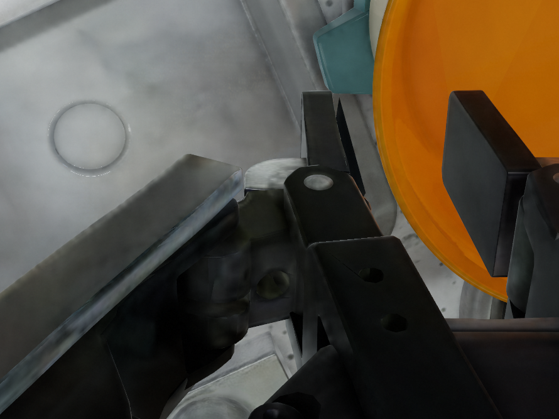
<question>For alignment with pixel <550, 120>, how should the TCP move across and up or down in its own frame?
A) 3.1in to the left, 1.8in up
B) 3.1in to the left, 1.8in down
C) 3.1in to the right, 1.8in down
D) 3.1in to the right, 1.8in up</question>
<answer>C)</answer>
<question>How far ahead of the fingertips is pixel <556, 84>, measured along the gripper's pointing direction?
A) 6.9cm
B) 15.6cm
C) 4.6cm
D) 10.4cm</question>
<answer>D)</answer>
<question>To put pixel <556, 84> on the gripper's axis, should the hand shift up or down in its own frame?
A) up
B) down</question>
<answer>B)</answer>
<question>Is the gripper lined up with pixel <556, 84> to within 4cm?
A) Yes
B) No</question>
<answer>B)</answer>
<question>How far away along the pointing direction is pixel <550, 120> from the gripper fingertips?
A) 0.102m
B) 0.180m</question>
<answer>A)</answer>
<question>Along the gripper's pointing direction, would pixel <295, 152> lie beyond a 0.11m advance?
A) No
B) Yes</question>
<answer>B)</answer>
